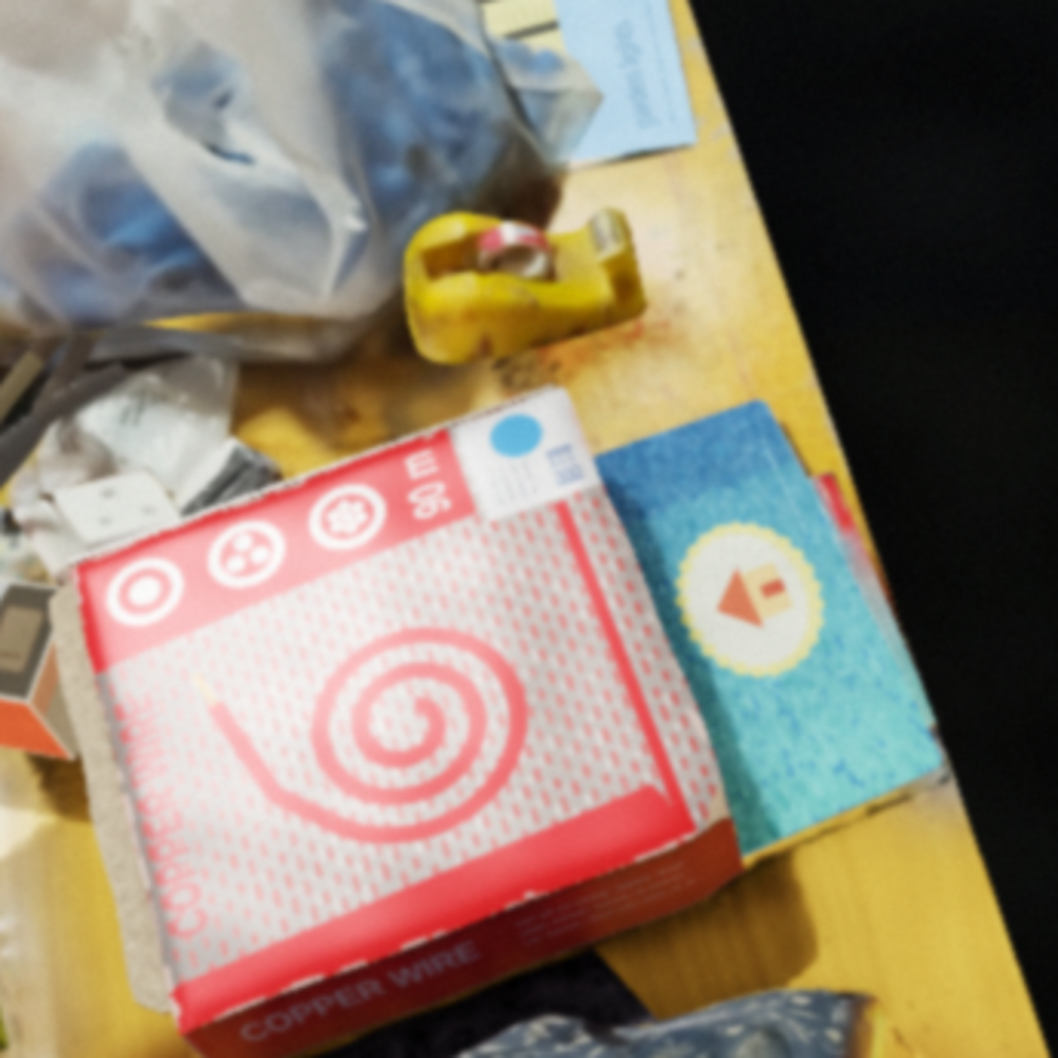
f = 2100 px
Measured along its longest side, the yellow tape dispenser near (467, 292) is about 10.5 cm.
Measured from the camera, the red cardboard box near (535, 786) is 79.4 cm away.
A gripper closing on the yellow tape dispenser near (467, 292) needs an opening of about 5.9 cm.
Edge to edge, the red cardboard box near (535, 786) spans 23.3 cm.
